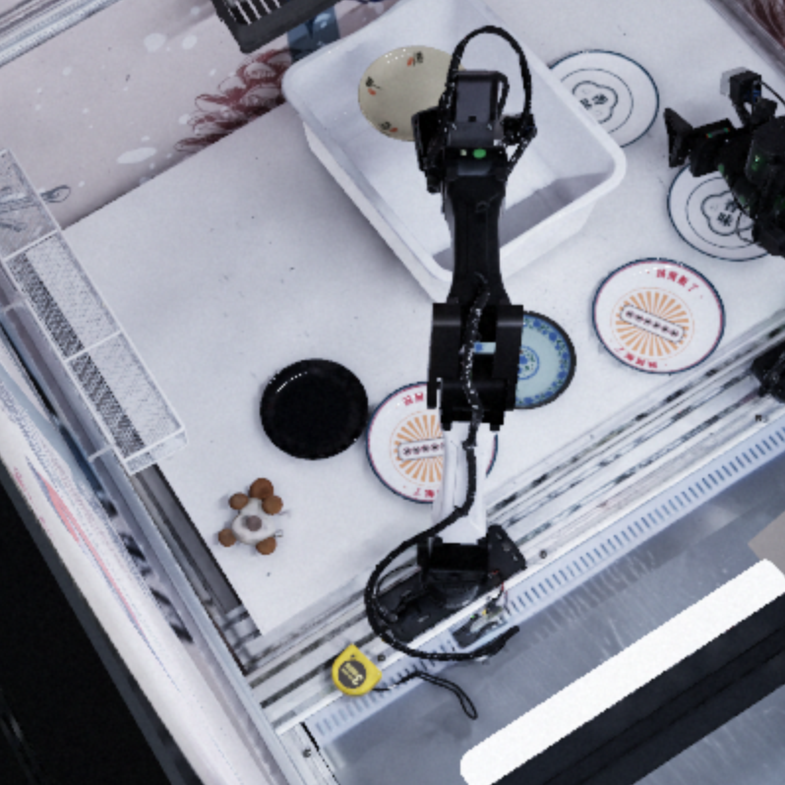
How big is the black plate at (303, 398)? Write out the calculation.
Real size ≈ 15.3 cm
Opposite edges: (260, 409), (369, 409)
Size in pixels = 369 - 260 = 109 px
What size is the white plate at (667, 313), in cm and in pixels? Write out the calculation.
Real size ≈ 17.9 cm
Opposite edges: (592, 316), (725, 316)
Size in pixels = 725 - 592 = 133 px
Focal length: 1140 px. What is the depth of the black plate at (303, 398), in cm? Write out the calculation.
Distance = focal length × real size / size in pixels = 1140 × 15.3 / 109 = 160.0 cm
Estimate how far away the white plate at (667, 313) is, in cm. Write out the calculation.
Distance = focal length × real size / size in pixels = 1140 × 17.9 / 133 = 153.4 cm
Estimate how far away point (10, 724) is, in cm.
209.9
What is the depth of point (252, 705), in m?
1.100
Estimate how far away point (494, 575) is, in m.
1.475
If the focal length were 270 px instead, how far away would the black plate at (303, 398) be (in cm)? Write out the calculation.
Distance = focal length × real size / size in pixels = 270 × 15.3 / 109 = 37.9 cm
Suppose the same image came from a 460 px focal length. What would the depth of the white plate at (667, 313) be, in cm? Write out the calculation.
Distance = focal length × real size / size in pixels = 460 × 17.9 / 133 = 61.9 cm
